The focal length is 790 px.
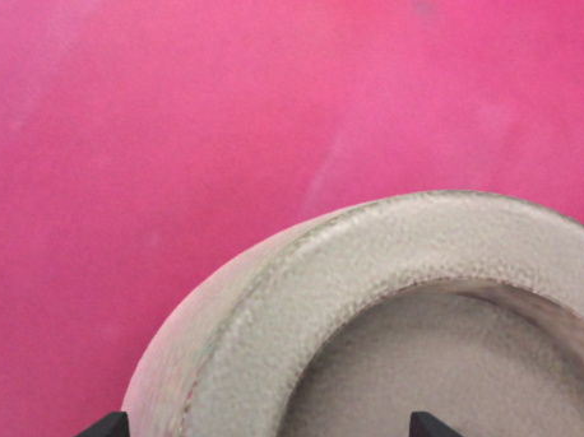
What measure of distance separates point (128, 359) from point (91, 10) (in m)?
0.133

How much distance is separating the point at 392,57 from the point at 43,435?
0.647 feet

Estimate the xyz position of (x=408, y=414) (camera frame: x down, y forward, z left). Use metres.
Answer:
(0.043, 0.174, -0.026)

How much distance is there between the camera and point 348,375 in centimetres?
17.3

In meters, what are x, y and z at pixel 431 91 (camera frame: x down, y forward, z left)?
(-0.052, 0.329, -0.057)

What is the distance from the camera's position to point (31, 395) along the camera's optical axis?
265 millimetres

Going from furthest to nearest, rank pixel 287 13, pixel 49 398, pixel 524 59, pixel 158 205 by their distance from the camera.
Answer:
1. pixel 524 59
2. pixel 287 13
3. pixel 158 205
4. pixel 49 398

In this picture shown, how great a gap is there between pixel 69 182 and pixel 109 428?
7.17 inches

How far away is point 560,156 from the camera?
13.22 inches

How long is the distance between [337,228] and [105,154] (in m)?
0.152

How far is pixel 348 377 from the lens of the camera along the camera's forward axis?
0.173 meters

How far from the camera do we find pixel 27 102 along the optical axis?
0.289m

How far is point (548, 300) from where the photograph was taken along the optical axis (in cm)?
17.1

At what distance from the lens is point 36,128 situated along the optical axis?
28.7cm

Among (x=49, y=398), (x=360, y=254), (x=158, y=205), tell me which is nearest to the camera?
(x=360, y=254)

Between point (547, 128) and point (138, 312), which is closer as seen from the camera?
point (138, 312)

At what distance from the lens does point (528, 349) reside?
7.26 inches

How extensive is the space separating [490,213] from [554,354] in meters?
0.040

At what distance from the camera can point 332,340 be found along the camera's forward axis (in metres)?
0.174

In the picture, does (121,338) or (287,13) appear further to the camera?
(287,13)

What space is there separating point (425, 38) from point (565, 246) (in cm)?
18.0

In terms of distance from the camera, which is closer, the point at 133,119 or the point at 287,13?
the point at 133,119

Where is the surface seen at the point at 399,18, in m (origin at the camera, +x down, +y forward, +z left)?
(-0.083, 0.334, -0.045)
